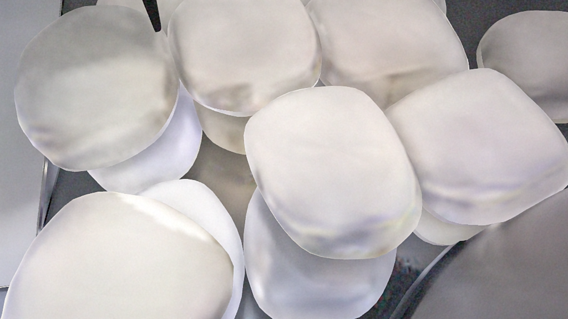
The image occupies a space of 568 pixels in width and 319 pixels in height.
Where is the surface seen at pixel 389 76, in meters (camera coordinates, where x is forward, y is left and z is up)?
(0.221, -0.062, 0.049)

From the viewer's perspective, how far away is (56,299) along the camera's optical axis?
154 mm

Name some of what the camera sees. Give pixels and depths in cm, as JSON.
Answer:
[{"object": "white wrapped rice cake", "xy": [100, 101], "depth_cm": 19.2}]

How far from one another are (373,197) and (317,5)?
13.5cm

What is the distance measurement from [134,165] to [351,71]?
0.141 metres

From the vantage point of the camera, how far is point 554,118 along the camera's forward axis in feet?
0.881

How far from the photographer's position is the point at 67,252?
0.533 feet

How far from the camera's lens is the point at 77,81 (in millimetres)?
194

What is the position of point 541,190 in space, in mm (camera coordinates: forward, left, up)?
(191, -129, -15)

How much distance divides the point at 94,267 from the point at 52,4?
25.3cm

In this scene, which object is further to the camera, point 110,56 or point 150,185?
point 150,185

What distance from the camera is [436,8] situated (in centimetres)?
24.9

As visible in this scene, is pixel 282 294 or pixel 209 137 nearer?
pixel 282 294

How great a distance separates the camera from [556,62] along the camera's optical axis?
0.850 feet

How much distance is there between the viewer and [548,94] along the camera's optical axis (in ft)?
0.837

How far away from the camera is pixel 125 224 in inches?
6.77

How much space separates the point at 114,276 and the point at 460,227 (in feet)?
0.600

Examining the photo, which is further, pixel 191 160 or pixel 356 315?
pixel 191 160
